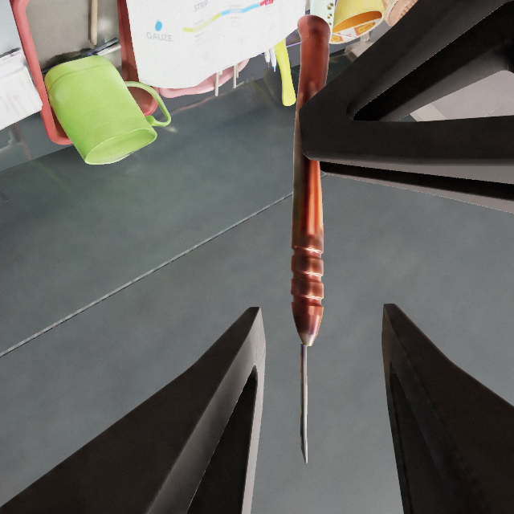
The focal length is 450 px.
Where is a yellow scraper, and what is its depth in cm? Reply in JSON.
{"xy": [282, 47], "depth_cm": 59.5}
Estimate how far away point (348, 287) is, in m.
0.58
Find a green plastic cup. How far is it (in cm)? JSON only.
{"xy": [96, 128], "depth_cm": 44.6}
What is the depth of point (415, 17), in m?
0.11
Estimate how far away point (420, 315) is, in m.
0.59
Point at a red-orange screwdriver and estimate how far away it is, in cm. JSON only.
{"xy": [307, 240], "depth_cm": 12.1}
